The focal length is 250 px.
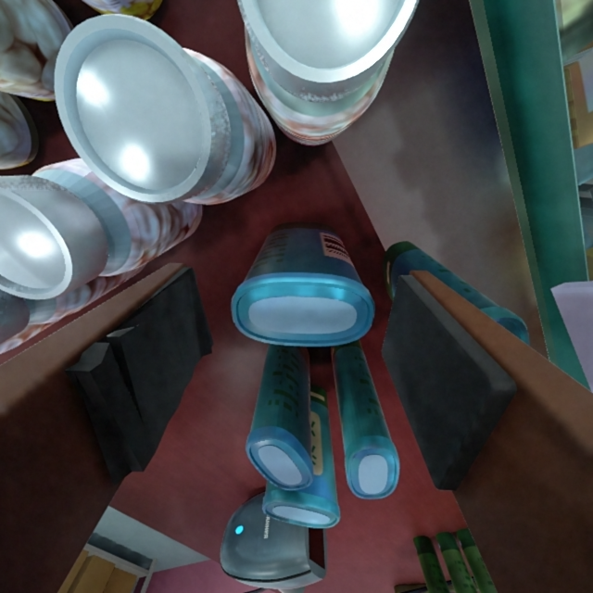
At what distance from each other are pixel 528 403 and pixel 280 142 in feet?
0.41

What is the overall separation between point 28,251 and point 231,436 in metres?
0.21

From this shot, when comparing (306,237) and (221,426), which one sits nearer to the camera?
(306,237)

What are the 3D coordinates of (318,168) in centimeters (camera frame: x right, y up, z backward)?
(1.1, 6.2, -12.1)

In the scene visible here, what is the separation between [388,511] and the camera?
0.28 meters

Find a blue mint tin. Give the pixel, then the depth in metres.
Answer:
[313, 266], 0.074 metres

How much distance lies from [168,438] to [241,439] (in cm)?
6.8

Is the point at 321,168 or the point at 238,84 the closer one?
the point at 238,84

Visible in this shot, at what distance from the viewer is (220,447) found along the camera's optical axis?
0.755 feet

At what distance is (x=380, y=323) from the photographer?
16.2 centimetres

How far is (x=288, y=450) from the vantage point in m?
0.10

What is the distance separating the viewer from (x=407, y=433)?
0.21m

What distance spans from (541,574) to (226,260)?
5.70 inches

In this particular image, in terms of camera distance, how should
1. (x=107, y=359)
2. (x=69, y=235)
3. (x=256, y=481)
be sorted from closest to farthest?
1. (x=107, y=359)
2. (x=69, y=235)
3. (x=256, y=481)

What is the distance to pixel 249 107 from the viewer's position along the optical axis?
0.07 metres

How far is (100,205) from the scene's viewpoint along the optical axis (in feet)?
0.23

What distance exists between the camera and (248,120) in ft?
0.21

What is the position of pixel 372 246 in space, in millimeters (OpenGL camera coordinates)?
(42, 28, -138)
